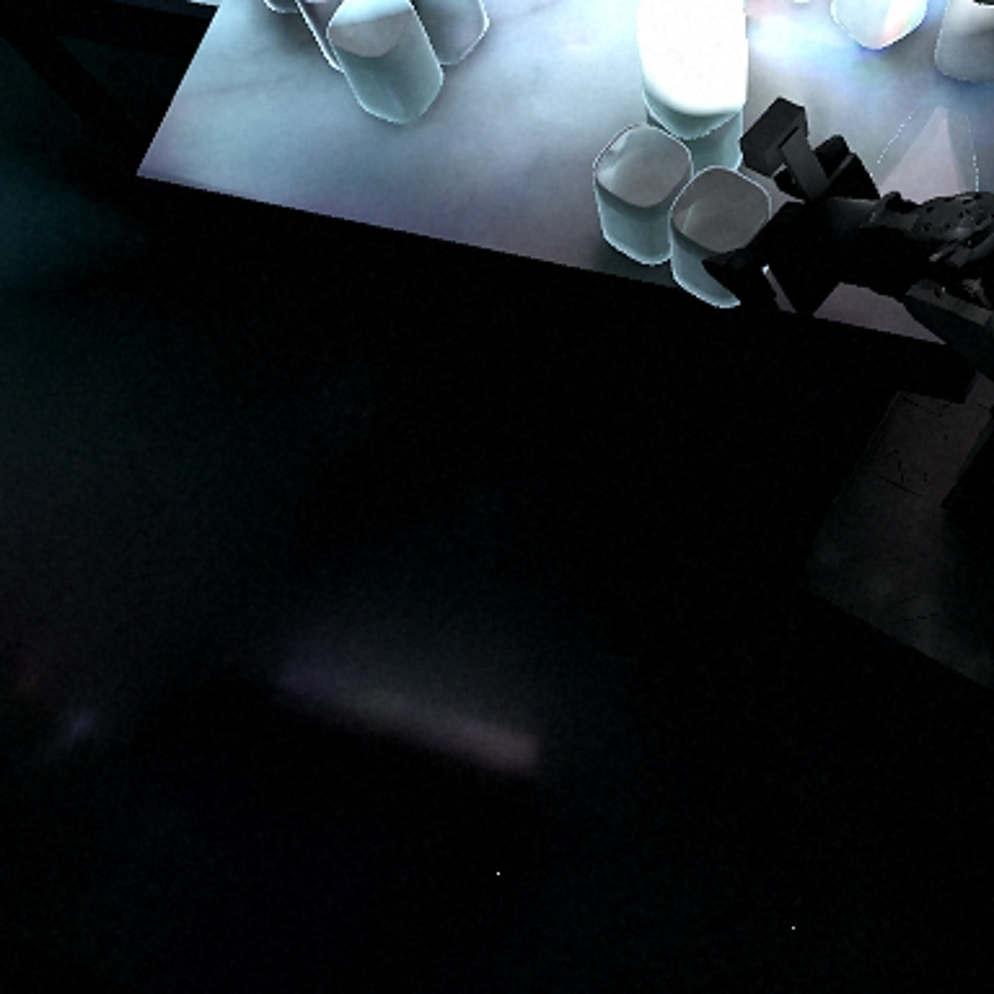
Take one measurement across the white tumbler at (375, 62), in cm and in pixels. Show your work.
Physical span ≈ 8.2 cm
Opposite edges: (347, 77), (426, 37)
Span in pixels = √((426 − 347)² + (77 − 37)²) = 89 px
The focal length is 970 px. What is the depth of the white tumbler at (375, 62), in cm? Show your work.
Distance from the camera = focal length × physical span / span in pixels = 970 × 8.2 / 89 = 89.4 cm
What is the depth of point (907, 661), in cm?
132.0
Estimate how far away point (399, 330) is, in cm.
132.6
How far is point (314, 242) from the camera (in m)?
0.994
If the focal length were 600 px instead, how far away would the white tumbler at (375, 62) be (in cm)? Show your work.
Distance from the camera = focal length × physical span / span in pixels = 600 × 8.2 / 89 = 55.3 cm
